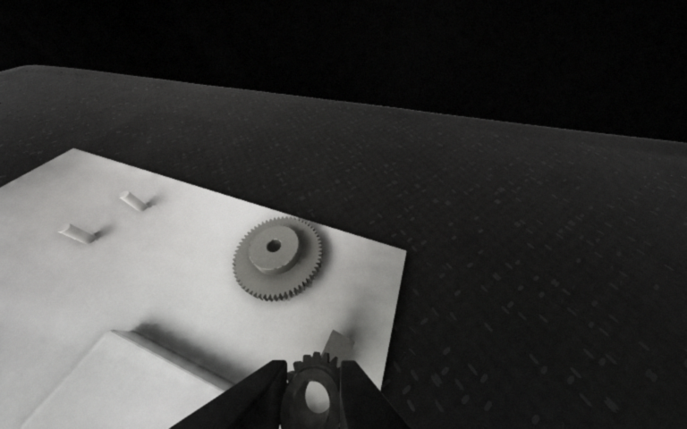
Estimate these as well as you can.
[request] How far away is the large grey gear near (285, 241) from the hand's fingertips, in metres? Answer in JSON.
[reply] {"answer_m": 0.090}
